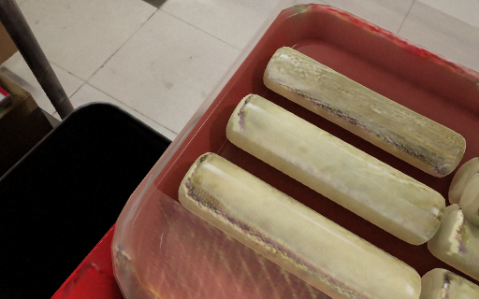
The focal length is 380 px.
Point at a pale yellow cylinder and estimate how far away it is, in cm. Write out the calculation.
Location: (343, 185)
Opposite edges: (233, 111), (439, 227)
Size in the image = √((439 − 233)² + (227 − 111)²) = 236 px
Real size ≈ 18.2 cm
Distance = focal length × real size / size in the image = 380 × 18.2 / 236 = 29.3 cm
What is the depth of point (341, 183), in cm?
30.2
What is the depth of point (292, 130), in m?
0.313
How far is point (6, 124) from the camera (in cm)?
80.9
